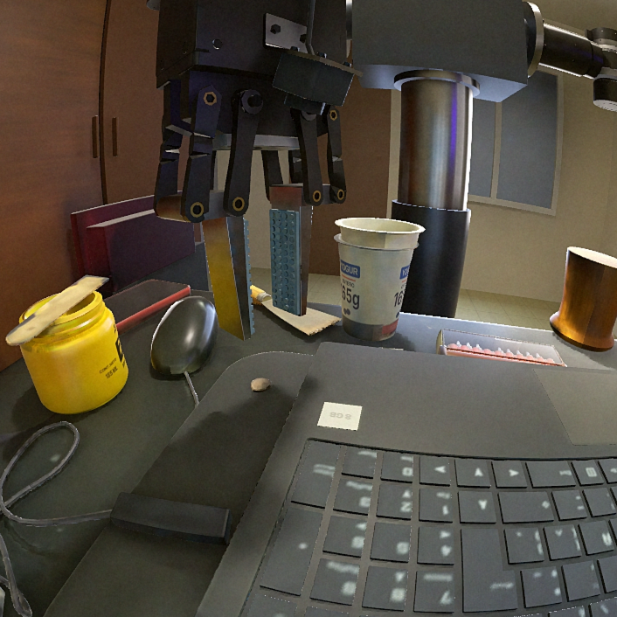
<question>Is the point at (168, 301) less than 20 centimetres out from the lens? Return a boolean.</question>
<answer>False</answer>
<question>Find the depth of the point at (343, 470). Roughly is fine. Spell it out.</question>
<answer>Thirteen centimetres.</answer>
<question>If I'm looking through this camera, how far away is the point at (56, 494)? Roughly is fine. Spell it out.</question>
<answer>Thirteen centimetres.</answer>
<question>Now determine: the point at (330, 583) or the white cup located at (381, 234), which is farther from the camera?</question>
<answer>The white cup located at (381, 234).</answer>
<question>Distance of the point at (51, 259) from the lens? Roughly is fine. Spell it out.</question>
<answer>Eighty-six centimetres.</answer>
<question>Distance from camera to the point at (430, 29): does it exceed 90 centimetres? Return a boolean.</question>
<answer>False</answer>
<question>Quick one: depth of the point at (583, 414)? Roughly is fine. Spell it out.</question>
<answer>Fifteen centimetres.</answer>
